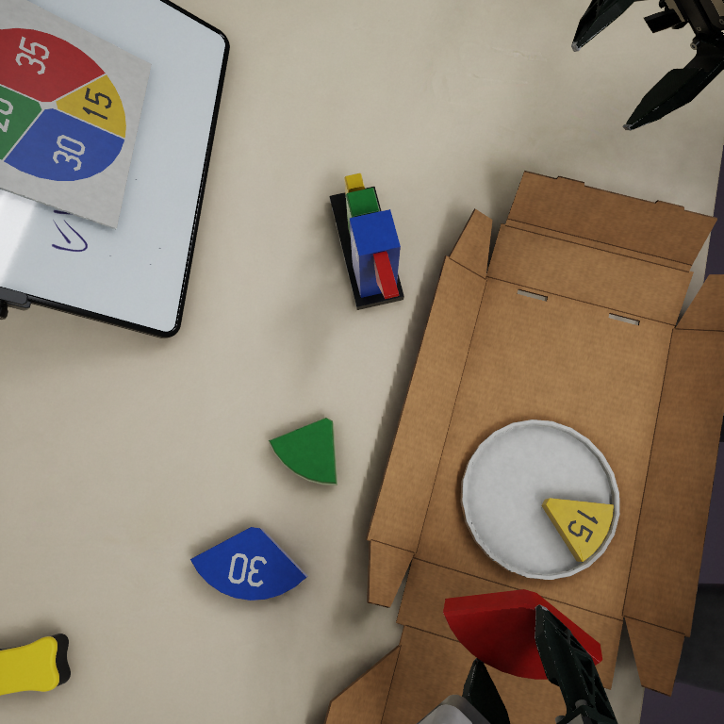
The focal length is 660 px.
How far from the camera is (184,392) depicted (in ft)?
1.725

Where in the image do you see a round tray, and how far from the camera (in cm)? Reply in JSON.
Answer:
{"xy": [551, 452], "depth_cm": 50.3}

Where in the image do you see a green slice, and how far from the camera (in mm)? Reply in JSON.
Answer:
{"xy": [295, 448], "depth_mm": 496}

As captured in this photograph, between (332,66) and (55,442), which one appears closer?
(55,442)

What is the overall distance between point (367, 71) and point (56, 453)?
0.428 meters

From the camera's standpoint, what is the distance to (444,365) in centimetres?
51.5

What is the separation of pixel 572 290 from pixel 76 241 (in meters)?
0.390

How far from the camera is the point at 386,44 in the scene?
2.004 ft

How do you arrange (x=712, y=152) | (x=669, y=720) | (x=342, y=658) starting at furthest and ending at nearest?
1. (x=669, y=720)
2. (x=712, y=152)
3. (x=342, y=658)

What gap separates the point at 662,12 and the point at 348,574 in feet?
1.421

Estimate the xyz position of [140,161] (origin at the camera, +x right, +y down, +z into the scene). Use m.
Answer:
(-0.178, -0.162, 0.530)

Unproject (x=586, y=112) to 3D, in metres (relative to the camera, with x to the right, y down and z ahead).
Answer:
(0.202, -0.224, 0.589)

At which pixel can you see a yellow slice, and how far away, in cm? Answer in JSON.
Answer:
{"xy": [584, 519], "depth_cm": 47.3}

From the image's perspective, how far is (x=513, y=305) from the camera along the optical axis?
0.538 m

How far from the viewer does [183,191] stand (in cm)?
54.9

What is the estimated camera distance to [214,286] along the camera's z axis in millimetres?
550

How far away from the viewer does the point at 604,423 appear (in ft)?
1.678

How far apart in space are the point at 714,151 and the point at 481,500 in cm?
37.2

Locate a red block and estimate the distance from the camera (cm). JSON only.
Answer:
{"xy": [389, 289], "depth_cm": 44.7}

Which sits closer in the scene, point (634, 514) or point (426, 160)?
point (634, 514)

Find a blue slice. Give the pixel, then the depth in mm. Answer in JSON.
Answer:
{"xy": [239, 564], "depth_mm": 475}

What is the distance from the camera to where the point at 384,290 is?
44.7 centimetres
